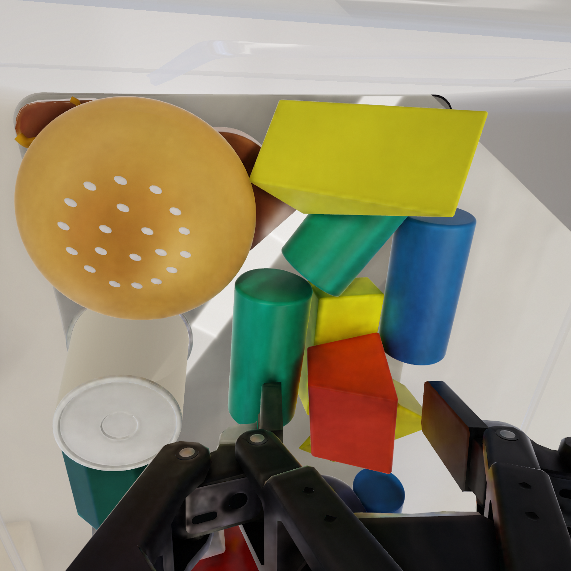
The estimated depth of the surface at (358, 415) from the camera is 155 mm.
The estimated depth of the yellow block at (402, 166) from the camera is 115 mm.
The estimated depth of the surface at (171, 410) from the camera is 133 mm.
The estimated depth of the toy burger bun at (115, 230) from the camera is 121 mm.
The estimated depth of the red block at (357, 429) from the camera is 159 mm.
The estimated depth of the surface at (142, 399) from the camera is 129 mm.
